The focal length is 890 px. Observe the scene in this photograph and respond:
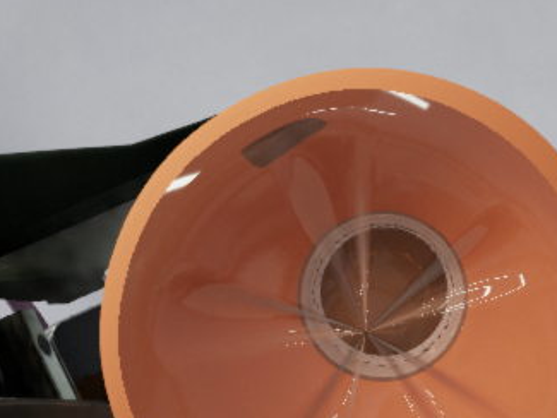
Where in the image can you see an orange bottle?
(268, 365)

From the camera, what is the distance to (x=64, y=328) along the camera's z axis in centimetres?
26.4

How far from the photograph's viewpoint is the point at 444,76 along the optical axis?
0.573 metres

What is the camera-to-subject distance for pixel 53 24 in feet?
2.392

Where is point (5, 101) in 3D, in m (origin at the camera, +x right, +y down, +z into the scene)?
(-0.230, -0.092, 0.802)

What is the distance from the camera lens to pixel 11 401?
9.7 centimetres

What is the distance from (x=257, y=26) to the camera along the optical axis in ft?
2.069

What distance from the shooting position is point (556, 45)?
525 millimetres

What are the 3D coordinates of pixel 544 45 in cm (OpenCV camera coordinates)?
(16.3, -10.1, 52.8)

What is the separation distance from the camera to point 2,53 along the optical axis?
775 mm

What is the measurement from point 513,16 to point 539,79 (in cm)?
4.3

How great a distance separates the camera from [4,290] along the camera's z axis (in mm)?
187
